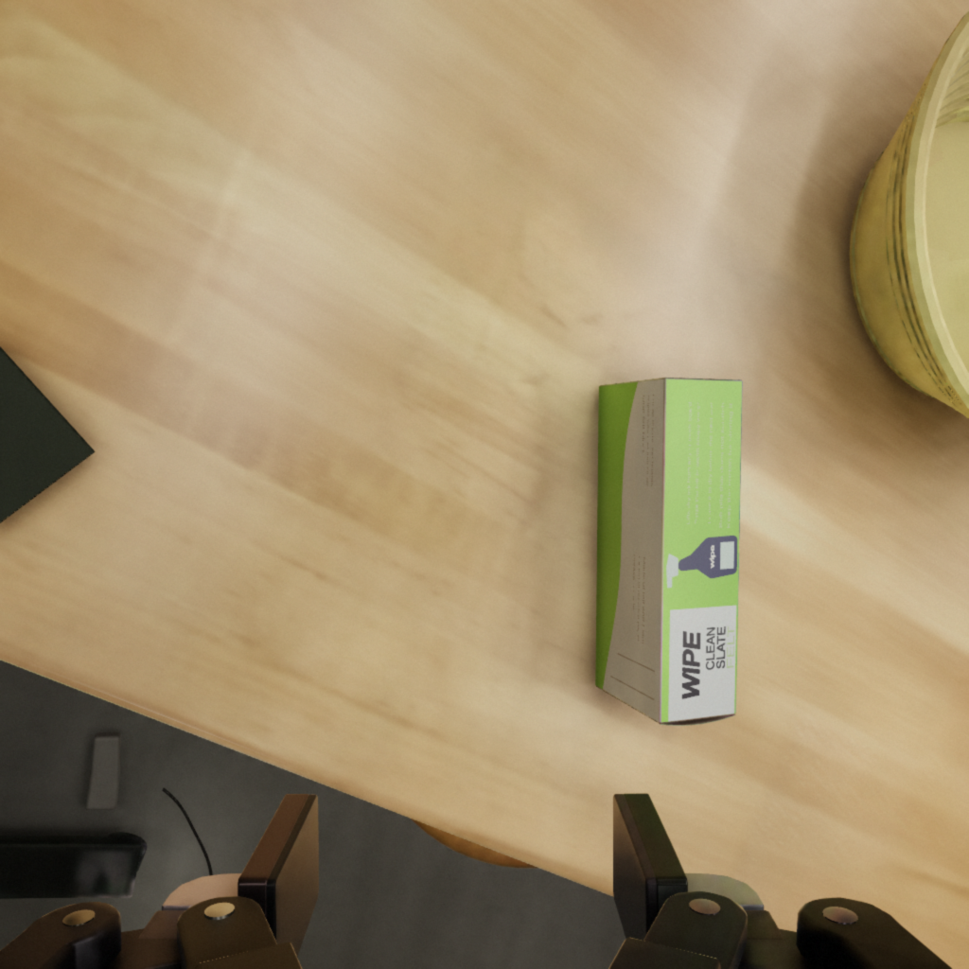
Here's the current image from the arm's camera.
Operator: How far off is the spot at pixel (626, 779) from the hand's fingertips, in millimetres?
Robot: Roughly 221 millimetres.
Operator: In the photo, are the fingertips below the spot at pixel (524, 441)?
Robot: Yes.
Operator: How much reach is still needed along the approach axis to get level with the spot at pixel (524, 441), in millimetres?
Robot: Estimated 180 millimetres.
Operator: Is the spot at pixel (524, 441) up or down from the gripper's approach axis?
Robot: In the gripper's own frame, the vertical direction toward the spot at pixel (524, 441) is up.
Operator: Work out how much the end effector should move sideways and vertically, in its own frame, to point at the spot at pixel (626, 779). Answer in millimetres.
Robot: It's 66 millimetres right and 62 millimetres down in the gripper's frame.
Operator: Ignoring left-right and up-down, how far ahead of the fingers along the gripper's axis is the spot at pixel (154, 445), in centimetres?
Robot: The spot at pixel (154, 445) is 13.2 centimetres ahead.
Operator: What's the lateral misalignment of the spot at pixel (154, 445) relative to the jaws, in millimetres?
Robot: That's 115 millimetres left.
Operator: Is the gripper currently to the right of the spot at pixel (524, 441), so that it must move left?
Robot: No
